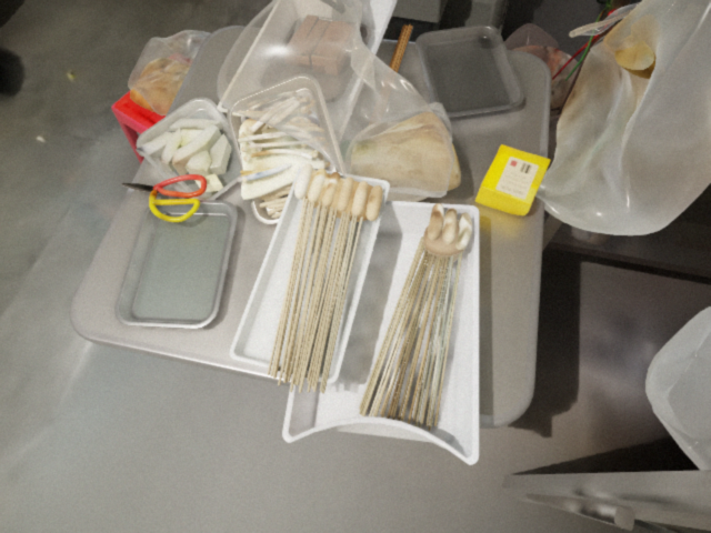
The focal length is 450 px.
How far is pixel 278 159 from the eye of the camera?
2.588 feet

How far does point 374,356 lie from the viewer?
0.709 m

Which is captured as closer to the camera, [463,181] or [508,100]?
[463,181]

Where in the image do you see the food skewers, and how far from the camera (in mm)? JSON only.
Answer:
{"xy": [438, 237], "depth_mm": 689}

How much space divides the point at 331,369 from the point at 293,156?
0.376m

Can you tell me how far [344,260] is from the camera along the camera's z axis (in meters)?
0.673

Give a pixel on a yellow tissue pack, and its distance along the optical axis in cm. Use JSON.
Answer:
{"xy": [507, 181], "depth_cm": 77.8}

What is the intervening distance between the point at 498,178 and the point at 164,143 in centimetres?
65.0

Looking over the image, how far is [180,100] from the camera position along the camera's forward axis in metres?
0.981

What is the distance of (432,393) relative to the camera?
25.96 inches

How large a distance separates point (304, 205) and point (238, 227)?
0.186m

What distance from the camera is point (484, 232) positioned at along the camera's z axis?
31.19 inches

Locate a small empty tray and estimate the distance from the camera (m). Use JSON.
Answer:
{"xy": [466, 84], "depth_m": 0.941}

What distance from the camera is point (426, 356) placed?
2.211 ft

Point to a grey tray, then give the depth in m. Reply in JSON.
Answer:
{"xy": [156, 297], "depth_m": 0.781}

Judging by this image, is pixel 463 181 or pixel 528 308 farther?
pixel 463 181

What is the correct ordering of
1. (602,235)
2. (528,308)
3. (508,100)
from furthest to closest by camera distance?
1. (602,235)
2. (508,100)
3. (528,308)

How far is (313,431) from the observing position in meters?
0.608

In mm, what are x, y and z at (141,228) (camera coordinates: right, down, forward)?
(-388, -70, 816)

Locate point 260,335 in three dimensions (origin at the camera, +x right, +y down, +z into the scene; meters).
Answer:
(-0.140, 0.102, 0.663)

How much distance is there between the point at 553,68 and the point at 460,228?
1.010m

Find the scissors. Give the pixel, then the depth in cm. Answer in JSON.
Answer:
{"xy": [144, 188], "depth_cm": 85.0}
